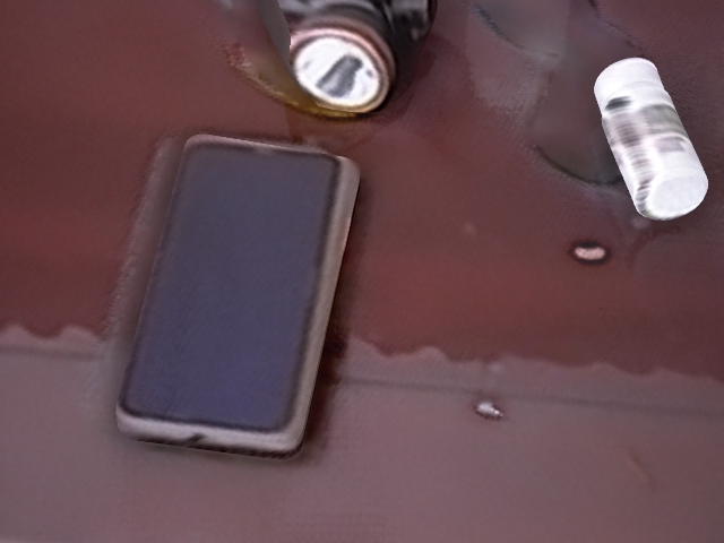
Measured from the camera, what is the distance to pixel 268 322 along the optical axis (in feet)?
2.35

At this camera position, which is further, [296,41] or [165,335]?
[296,41]

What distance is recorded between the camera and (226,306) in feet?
2.37

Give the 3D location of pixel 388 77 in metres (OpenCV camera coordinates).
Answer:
(0.011, -0.082, 0.791)

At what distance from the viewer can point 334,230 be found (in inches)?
29.43

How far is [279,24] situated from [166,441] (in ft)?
0.68

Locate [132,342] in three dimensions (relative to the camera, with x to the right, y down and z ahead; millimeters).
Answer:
(-87, 27, 712)

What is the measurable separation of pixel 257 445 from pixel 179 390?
38mm

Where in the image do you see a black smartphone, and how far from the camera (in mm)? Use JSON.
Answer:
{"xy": [253, 375], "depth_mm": 703}

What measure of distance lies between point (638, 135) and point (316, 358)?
160 millimetres

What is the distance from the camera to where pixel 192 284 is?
28.72 inches

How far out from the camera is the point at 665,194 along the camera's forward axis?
743 millimetres

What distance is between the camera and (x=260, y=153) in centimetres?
77.3

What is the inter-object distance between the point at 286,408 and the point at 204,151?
0.439 feet

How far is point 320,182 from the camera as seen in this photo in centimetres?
76.3

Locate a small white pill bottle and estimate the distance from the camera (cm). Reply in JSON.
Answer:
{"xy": [655, 192], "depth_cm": 74.1}

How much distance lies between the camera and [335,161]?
0.77m

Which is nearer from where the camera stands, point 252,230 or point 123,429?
point 123,429

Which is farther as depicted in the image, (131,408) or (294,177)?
(294,177)
